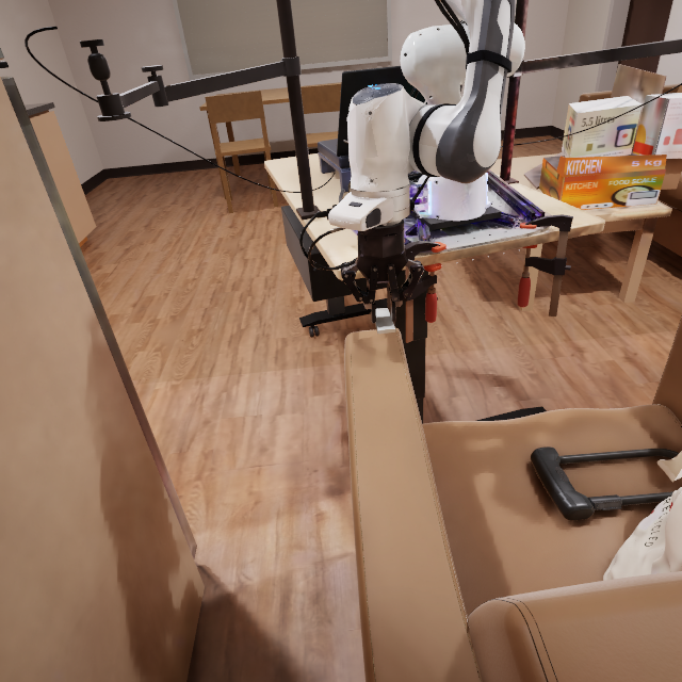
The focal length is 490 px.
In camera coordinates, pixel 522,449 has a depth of 931 millimetres.
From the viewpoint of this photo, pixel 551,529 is 794 millimetres away.
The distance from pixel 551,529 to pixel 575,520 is 44 millimetres.
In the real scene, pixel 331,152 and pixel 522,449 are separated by 1103 millimetres, point to point.
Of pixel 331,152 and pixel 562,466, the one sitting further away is pixel 331,152.
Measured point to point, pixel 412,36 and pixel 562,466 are 878 millimetres apart.
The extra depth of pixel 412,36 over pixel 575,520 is 182 millimetres.
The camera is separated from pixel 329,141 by 1726 millimetres.
